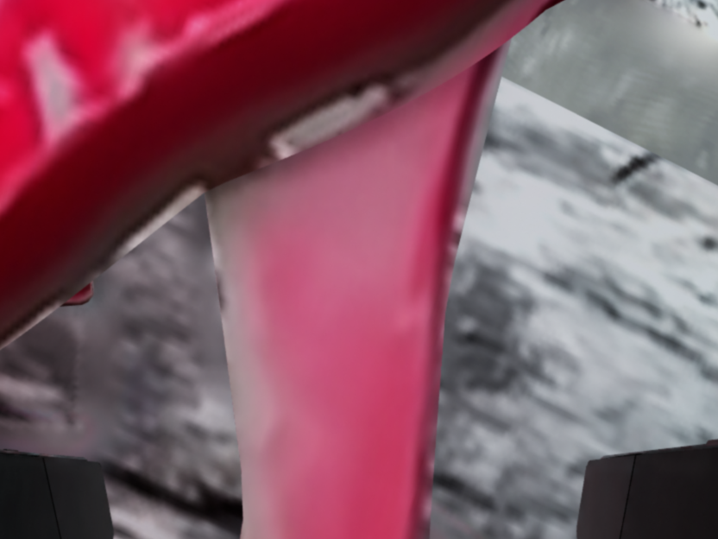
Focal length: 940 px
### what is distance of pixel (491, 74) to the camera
about 0.141 metres

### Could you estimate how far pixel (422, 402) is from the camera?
about 0.142 metres

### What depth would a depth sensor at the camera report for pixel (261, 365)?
about 0.142 metres

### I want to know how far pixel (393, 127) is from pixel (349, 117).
about 0.009 metres

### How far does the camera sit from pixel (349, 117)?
about 0.134 metres

